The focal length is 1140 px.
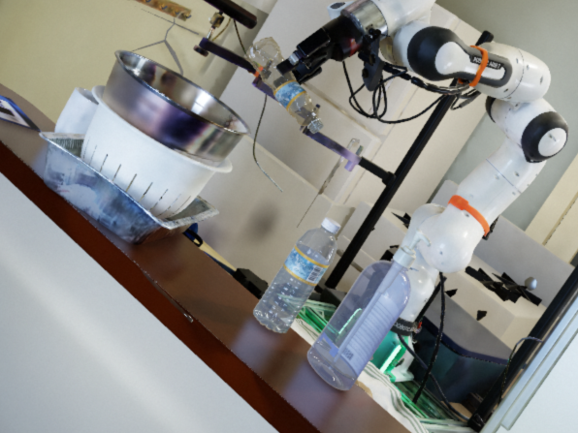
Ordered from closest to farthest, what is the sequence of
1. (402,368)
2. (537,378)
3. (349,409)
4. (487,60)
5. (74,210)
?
(537,378), (349,409), (74,210), (487,60), (402,368)

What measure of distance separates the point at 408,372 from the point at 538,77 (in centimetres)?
77.9

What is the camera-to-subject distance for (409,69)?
2.15m

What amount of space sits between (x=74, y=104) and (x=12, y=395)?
534 millimetres

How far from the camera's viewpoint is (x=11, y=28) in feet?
12.33

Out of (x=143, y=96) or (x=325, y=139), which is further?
(x=325, y=139)

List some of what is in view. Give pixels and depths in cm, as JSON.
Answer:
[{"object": "clear bottle", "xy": [269, 56], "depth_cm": 206.2}, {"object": "booklet", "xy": [15, 116], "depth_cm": 206.8}, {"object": "water bottle", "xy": [272, 304], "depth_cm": 178.9}, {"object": "soap bottle", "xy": [387, 300], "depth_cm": 169.2}, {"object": "aluminium tray", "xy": [70, 170], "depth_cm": 179.9}]

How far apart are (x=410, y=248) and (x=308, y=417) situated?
31.4 centimetres

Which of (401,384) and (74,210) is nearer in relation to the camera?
(74,210)

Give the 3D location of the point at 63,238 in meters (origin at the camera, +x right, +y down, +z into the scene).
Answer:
(-0.373, 0.037, 1.889)

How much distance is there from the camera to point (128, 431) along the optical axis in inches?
69.98

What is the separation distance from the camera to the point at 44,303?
74.62 inches

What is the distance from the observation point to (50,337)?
1880mm

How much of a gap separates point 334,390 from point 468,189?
0.90 m

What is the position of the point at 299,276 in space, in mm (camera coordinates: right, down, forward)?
(16, 93, 1773)

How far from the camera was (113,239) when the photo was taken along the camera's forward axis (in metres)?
1.78

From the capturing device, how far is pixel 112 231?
1800 millimetres

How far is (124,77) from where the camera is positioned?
180.4cm
